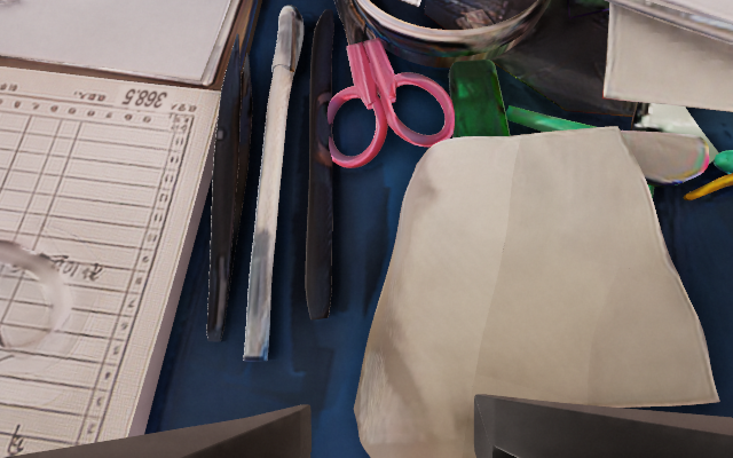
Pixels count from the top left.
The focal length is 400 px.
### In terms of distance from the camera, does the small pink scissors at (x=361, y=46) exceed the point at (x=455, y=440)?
yes

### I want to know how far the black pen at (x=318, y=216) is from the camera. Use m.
0.148m or so.

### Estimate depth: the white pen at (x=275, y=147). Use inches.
I'd estimate 6.1in.

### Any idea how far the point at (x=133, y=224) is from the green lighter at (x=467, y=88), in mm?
It's about 139mm.

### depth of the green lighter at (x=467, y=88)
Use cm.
That's 15.9cm.

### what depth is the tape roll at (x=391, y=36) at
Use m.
The camera is 0.166m from the tape roll at (x=391, y=36).

